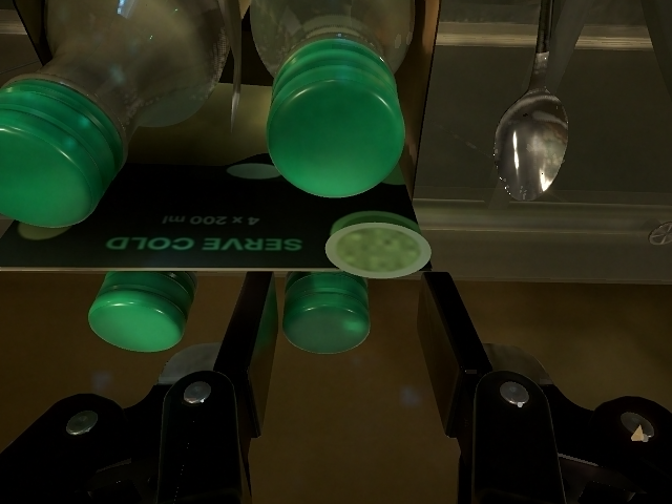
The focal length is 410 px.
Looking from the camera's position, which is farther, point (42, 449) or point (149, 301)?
point (149, 301)

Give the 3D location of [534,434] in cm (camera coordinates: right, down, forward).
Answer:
(3.2, 2.9, 6.6)

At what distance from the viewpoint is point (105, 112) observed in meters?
0.09

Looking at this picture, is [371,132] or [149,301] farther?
[149,301]

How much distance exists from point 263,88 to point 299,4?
2.91 inches

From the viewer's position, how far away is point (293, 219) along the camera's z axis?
0.367ft

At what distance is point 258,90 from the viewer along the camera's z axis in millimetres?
166

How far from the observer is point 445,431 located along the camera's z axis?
0.303 ft

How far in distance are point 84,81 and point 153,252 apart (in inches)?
1.57

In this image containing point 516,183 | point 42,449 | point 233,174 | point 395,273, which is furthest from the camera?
point 516,183

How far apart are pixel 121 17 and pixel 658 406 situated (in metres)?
0.14

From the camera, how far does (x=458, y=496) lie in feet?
0.26

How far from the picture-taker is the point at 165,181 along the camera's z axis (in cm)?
12.1

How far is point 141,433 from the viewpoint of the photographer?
73 millimetres

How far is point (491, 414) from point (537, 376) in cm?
2.1

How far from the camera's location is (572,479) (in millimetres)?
71

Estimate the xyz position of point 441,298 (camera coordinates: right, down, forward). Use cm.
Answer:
(2.6, 1.1, 10.0)
